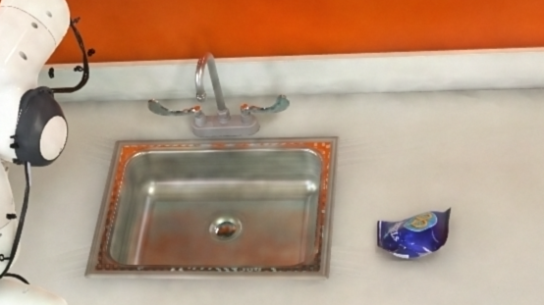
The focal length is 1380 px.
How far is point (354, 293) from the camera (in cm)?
257.7
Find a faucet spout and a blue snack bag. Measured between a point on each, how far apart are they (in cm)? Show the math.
Faucet spout: pixel (206, 56), depth: about 278.4 cm
Blue snack bag: pixel (390, 235), depth: about 259.2 cm
Difference in the image plane: about 47.2 cm
Depth difference = 278.4 - 259.2 = 19.2 cm
Distance = sqrt(difference in the image plane^2 + depth difference^2) = sqrt(47.2^2 + 19.2^2) = 51.0 cm
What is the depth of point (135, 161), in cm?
295.9
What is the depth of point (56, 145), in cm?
209.9
